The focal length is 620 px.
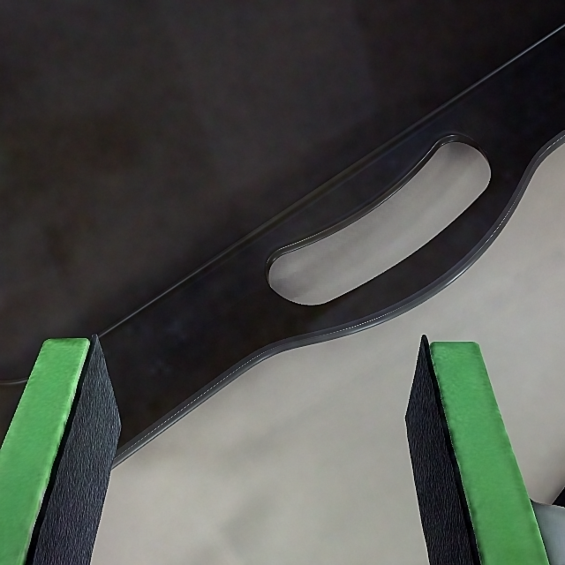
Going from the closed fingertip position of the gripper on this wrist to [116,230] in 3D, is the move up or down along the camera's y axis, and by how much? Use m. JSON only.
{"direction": "up", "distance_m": 0.028}

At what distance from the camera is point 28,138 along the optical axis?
5.97 inches

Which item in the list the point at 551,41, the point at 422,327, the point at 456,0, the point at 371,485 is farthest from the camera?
the point at 371,485

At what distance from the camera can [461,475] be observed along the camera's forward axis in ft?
0.24

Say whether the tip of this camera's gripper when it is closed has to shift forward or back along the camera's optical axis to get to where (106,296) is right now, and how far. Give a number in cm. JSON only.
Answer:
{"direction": "forward", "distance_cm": 7.3}

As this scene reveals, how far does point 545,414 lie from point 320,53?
0.699ft

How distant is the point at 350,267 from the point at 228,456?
0.262 ft

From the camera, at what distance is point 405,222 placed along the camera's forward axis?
0.22 meters

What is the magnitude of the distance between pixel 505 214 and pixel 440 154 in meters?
0.04

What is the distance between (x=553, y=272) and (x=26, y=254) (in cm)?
20.9

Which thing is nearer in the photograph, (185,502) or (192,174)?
(192,174)

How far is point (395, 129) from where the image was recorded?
7.82 inches

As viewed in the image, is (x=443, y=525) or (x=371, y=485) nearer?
(x=443, y=525)

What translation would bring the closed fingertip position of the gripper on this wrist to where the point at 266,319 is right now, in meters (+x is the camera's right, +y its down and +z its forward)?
(-0.001, -0.004, 0.078)

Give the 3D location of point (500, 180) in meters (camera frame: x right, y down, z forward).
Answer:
(0.067, -0.031, 0.193)

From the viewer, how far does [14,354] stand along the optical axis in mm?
170

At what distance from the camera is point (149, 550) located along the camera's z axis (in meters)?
0.22

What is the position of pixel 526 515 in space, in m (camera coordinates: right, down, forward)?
(0.028, 0.026, 0.070)

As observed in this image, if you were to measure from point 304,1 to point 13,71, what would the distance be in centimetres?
7.8

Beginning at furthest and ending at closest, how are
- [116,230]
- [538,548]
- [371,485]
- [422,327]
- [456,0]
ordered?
[371,485] > [422,327] > [456,0] > [116,230] > [538,548]

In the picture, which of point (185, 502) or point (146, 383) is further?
point (185, 502)

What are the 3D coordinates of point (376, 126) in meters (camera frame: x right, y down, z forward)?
(0.029, -0.049, 0.195)

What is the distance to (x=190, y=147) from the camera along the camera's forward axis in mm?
171

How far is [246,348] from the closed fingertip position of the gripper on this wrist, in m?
0.07

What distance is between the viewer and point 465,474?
2.94 inches

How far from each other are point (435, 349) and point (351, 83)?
0.386 feet

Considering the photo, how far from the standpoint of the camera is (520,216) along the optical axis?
244mm
